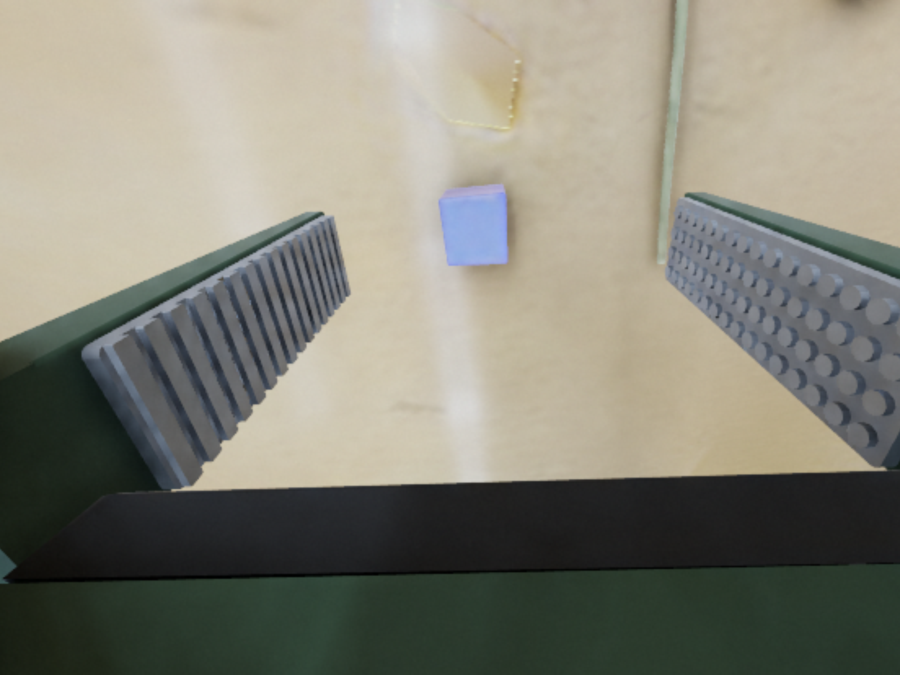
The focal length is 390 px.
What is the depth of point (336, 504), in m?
0.02
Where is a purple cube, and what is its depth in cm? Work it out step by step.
Location: (481, 209)
Edges: (471, 187), (475, 264)
Apparent size = sqrt((475 - 471)^2 + (264 - 187)^2) = 77 px
True size ≈ 3.3 cm
Distance from the camera = focal length * true size / apparent size = 390 * 3.3 / 77 = 16.7 cm
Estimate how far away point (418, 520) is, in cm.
2.1
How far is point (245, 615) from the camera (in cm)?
1.7
